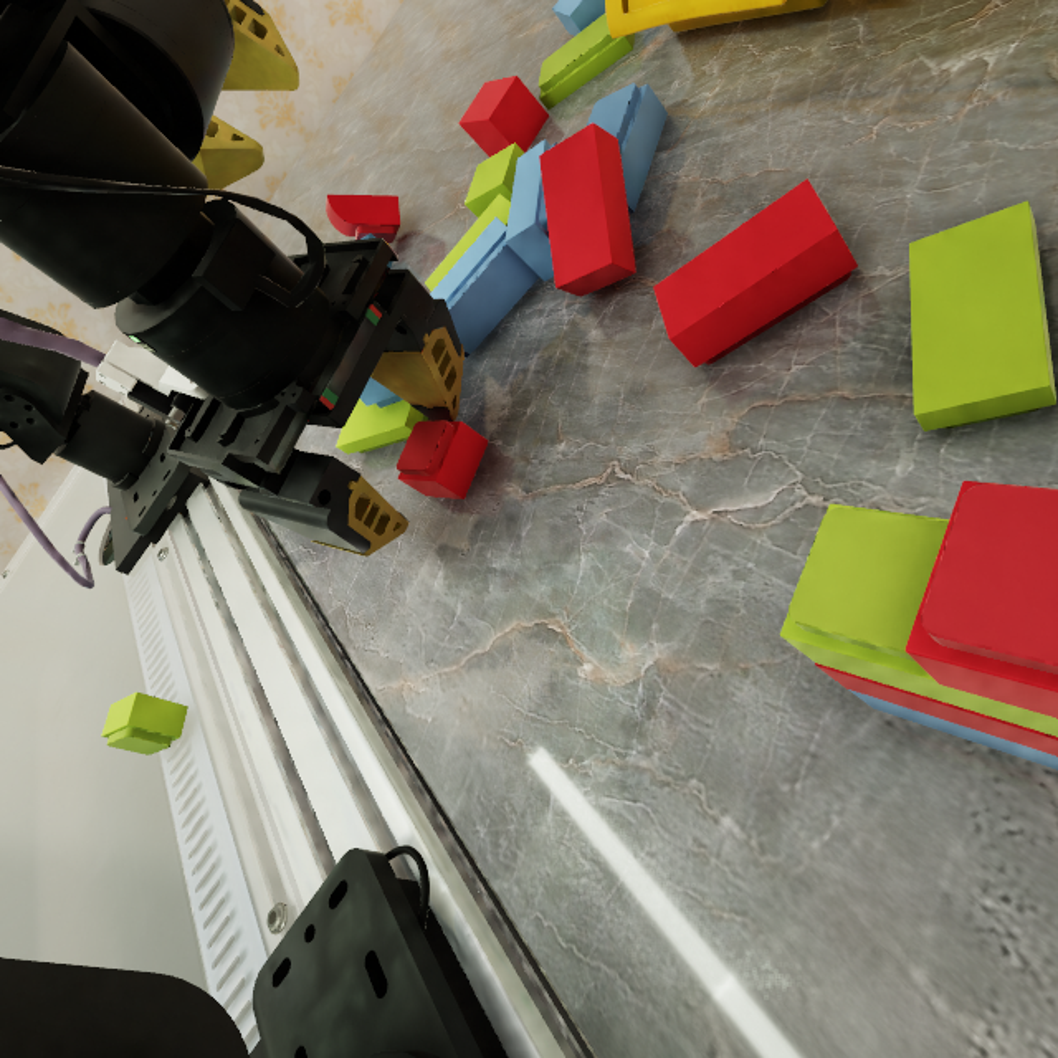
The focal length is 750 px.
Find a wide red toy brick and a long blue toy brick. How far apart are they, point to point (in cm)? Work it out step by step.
Wide red toy brick: pixel (781, 262), depth ≈ 25.1 cm
Long blue toy brick: pixel (498, 288), depth ≈ 38.5 cm
Difference in the image plane ≈ 10.6 cm
Depth difference = 38.5 − 25.1 = 13.4 cm
Straight-line distance = √(difference in the image plane² + depth difference²) = √(10.6² + 13.4²) = 17.1 cm
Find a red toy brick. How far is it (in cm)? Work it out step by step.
Pixel: (594, 230)
Edges: (576, 132), (597, 289)
Size in the image = √((597 − 576)² + (289 − 132)²) = 158 px
Physical size ≈ 6.8 cm
Distance = focal length × physical size / size in the image = 750 × 6.8 / 158 = 32.3 cm
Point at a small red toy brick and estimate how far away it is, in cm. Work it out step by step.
Pixel: (450, 445)
Edges: (406, 443), (475, 472)
Size in the image = √((475 − 406)² + (472 − 443)²) = 75 px
Physical size ≈ 3.6 cm
Distance = focal length × physical size / size in the image = 750 × 3.6 / 75 = 36.0 cm
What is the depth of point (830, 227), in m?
0.243
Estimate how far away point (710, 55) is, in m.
0.378
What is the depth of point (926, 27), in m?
0.287
